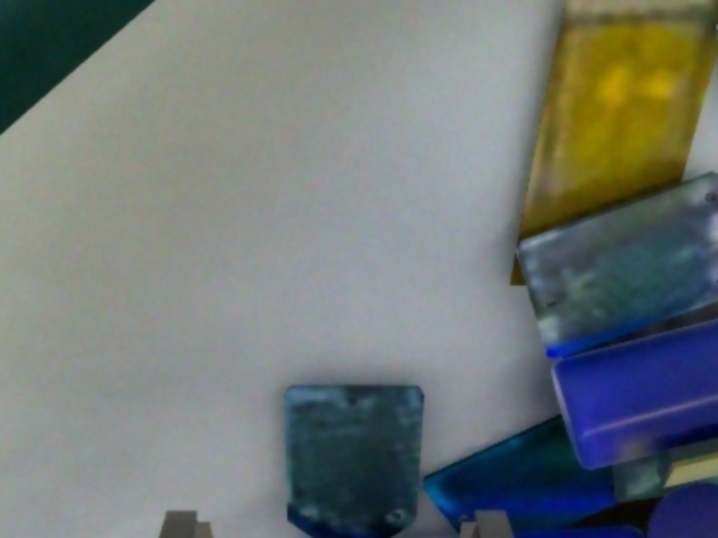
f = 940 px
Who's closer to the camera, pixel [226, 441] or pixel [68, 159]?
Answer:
pixel [68, 159]
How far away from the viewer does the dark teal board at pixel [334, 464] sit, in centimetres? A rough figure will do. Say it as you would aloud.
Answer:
seventeen centimetres
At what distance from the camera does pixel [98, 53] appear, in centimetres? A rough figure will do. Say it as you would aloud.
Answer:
fourteen centimetres
